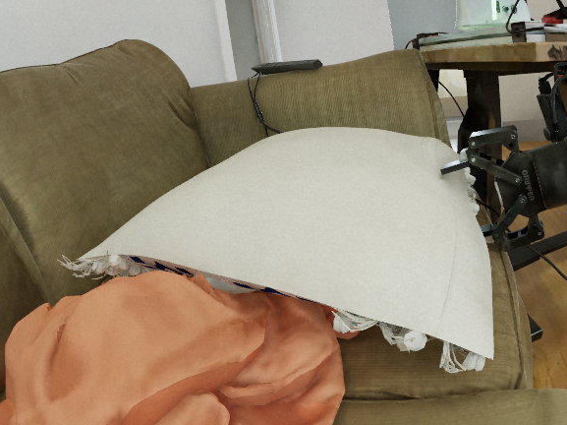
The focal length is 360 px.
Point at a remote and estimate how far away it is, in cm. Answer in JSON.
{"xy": [267, 67], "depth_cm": 87.1}
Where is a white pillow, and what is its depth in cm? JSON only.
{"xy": [300, 228], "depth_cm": 30.2}
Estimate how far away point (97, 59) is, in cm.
71.3
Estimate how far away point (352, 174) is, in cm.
36.9
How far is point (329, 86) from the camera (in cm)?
78.3
